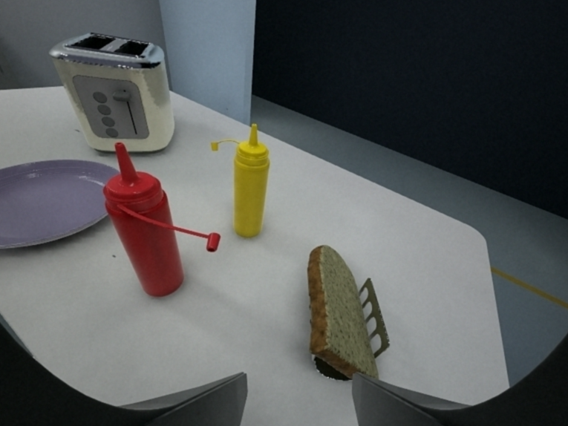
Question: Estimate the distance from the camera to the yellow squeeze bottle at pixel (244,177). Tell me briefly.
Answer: Around 11.8 inches.

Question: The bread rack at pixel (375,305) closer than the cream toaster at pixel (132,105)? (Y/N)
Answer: Y

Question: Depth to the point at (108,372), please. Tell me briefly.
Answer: 9.2 inches or so.

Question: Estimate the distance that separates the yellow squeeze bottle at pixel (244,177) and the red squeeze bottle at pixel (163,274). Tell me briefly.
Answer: 5.7 inches

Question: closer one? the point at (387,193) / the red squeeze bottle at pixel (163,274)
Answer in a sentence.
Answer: The red squeeze bottle at pixel (163,274) is closer.

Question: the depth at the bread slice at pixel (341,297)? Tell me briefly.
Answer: 9.9 inches, roughly.

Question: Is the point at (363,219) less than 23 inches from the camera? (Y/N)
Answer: Y

